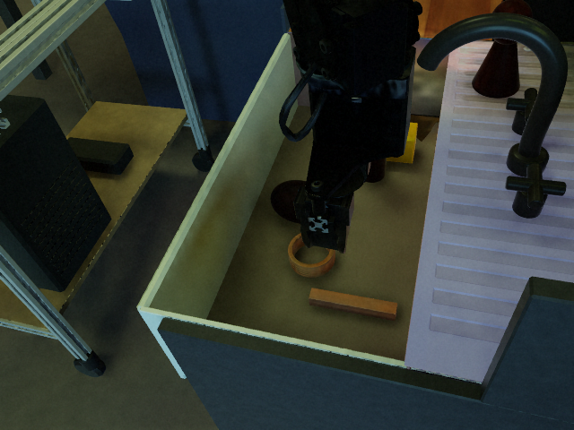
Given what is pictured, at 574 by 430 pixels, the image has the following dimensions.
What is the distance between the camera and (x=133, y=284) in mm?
996

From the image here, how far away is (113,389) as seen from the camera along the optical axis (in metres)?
0.853

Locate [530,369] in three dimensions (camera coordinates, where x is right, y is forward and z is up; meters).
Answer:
(0.105, 0.216, -0.067)

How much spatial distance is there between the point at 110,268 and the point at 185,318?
0.787 meters

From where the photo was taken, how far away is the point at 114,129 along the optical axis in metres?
1.057

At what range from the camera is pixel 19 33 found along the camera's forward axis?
0.445 m

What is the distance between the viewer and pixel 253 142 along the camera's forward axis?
458mm

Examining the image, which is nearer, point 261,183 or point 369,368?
point 369,368

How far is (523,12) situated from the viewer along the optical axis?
1.194 ft

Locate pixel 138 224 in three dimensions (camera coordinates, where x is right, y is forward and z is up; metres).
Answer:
(-0.329, 1.104, -0.021)

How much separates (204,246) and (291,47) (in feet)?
0.845

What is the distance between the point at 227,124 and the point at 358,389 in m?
1.095

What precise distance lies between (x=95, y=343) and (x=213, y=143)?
1.857 feet

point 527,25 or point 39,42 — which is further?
point 39,42

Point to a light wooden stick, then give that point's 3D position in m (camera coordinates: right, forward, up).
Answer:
(347, 305), at (0.047, 0.390, -0.071)

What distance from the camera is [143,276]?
3.304 ft

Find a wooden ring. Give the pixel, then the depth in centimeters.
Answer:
[306, 272], 41.8 centimeters

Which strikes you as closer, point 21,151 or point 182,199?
point 21,151

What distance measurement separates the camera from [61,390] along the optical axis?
86.3 cm
